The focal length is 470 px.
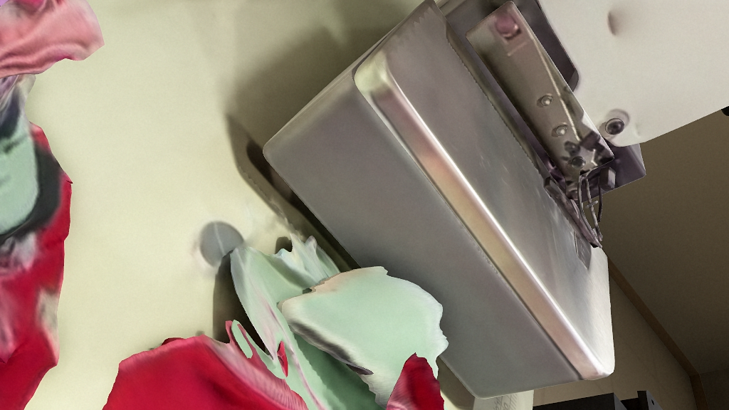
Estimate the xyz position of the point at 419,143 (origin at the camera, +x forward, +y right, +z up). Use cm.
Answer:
(21.0, 2.4, 2.7)

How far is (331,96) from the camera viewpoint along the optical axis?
0.217 m

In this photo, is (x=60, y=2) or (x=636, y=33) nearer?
(x=60, y=2)

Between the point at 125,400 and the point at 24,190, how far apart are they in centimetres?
8.2

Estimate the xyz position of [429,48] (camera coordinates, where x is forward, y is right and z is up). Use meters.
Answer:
(0.248, 0.034, 0.082)

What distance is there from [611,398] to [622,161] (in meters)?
0.334

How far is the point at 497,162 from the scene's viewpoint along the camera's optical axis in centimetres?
25.4

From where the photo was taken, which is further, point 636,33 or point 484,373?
point 484,373

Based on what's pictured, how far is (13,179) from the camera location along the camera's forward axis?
164 millimetres

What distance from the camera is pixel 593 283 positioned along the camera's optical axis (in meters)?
0.293

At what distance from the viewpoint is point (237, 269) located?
0.726 ft

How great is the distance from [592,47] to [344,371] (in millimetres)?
215

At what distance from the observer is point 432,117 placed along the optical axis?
0.710ft

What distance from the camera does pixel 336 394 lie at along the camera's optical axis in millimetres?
224

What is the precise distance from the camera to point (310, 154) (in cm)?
23.6

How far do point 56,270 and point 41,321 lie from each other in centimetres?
2.1

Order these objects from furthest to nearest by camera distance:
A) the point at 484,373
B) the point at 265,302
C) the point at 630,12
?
the point at 484,373 > the point at 630,12 > the point at 265,302

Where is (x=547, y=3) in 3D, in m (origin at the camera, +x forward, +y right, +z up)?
(0.250, 0.097, 0.106)

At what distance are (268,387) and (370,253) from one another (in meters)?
0.096

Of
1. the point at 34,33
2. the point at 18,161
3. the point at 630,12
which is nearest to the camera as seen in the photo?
the point at 34,33

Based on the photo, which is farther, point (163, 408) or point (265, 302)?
point (265, 302)

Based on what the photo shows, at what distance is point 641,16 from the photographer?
240 mm

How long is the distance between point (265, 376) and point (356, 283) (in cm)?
7.0
